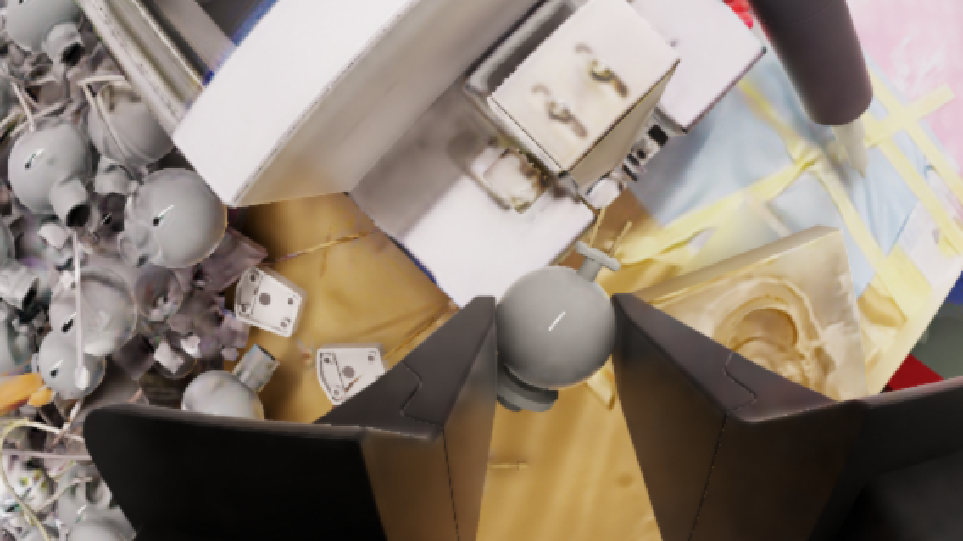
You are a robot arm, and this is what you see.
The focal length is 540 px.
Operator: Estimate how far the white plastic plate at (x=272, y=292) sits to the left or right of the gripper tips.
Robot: 11.6 centimeters left, approximately.
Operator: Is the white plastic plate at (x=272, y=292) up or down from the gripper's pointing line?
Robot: Move the gripper down.
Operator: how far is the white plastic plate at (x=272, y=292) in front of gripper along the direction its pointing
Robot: Estimated 10.6 centimeters.
